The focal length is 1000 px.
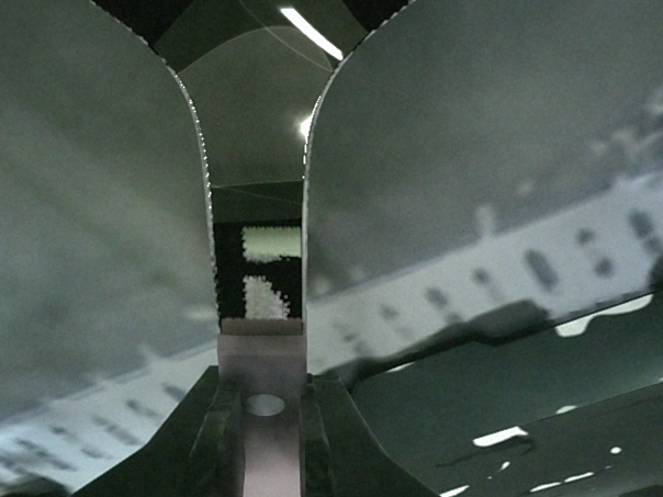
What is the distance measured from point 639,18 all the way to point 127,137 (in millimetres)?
86

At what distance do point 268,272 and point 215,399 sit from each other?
19 mm

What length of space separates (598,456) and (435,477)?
0.146 ft

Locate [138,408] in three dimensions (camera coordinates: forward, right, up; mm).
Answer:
(237, -46, -38)

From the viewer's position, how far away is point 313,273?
20.4 centimetres

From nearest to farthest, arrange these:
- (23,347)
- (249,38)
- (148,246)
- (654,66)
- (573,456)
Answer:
(249,38) < (654,66) < (148,246) < (23,347) < (573,456)

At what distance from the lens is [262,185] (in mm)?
105

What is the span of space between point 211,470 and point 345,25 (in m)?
0.045

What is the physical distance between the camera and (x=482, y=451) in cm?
26.6

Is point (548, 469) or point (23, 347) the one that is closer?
point (23, 347)

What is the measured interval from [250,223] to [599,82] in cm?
8.6

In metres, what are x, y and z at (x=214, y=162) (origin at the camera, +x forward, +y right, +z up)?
(0.103, -0.012, 0.009)

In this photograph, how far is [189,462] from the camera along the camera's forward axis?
0.100 meters

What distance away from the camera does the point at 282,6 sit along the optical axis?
0.308 feet

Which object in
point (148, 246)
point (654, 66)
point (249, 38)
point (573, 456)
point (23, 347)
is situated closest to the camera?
point (249, 38)

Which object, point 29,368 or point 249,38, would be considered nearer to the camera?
point 249,38

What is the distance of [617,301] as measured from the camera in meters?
0.217

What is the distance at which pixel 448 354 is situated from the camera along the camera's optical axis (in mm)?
223

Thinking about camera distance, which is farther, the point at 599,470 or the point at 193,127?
the point at 599,470

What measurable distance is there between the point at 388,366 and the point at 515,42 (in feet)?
0.302

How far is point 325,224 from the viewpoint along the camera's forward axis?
0.193 meters

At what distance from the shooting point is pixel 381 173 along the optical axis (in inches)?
7.22

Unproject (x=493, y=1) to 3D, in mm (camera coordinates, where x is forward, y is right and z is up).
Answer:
(157, 25, 38)
